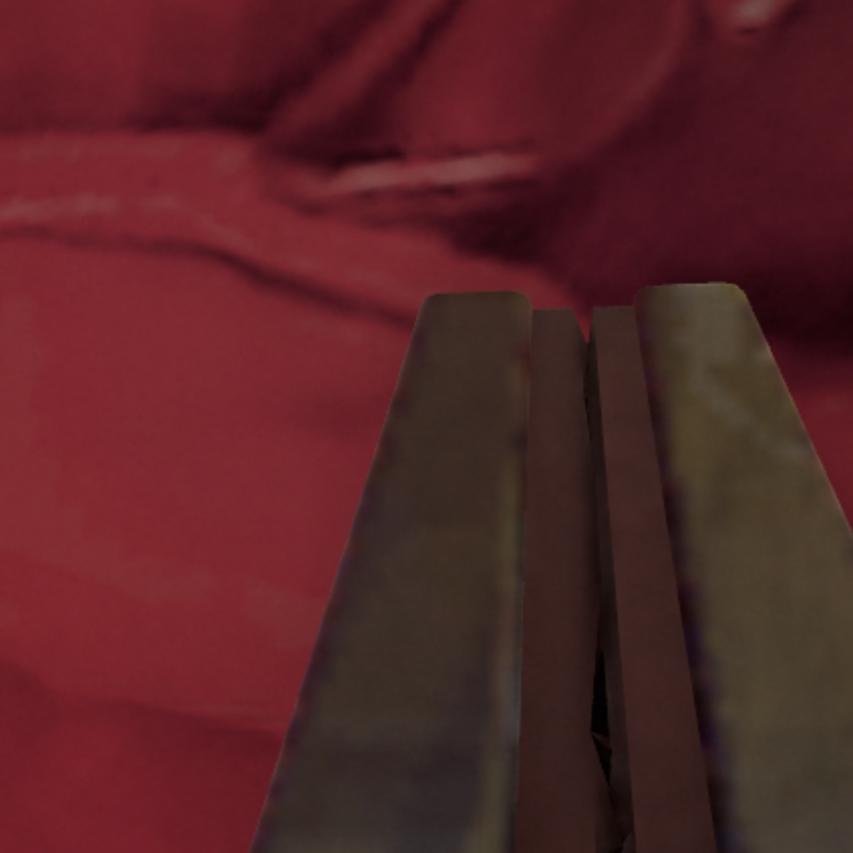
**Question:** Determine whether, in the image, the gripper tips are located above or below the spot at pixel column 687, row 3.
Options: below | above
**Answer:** below

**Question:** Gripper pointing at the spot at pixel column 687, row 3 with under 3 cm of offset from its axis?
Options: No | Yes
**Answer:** Yes

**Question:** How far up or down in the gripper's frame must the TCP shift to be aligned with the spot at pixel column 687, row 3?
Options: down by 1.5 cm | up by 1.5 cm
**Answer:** up by 1.5 cm

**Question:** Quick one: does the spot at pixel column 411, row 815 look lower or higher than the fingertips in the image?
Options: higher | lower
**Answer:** lower

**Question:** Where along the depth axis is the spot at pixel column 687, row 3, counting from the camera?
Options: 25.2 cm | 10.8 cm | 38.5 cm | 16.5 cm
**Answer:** 10.8 cm

